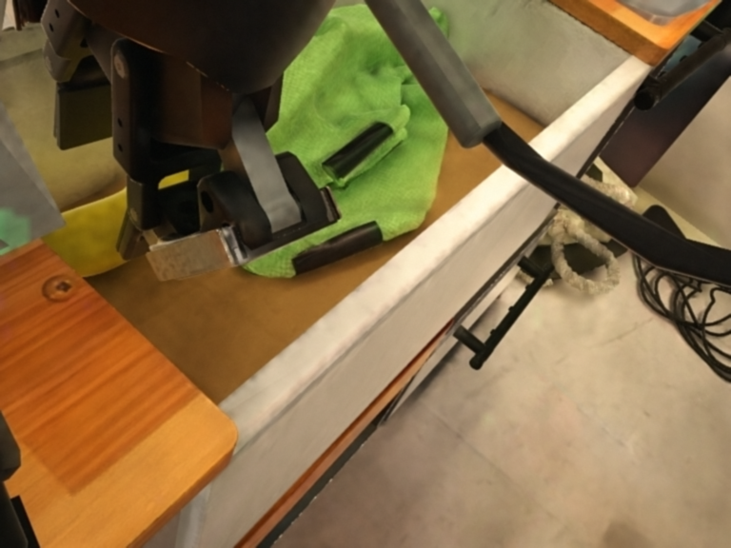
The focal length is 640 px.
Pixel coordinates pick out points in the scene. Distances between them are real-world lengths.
point-to-point distance the spot at pixel (570, 479)–the spot at pixel (569, 159): 24.3 inches
the spot at pixel (615, 115) camera range: 15.0 inches
dist the spot at pixel (278, 460) to the spot at pixel (300, 94): 6.8 inches
Distance (the spot at pixel (232, 216), the spot at pixel (713, 162)): 60.1 inches
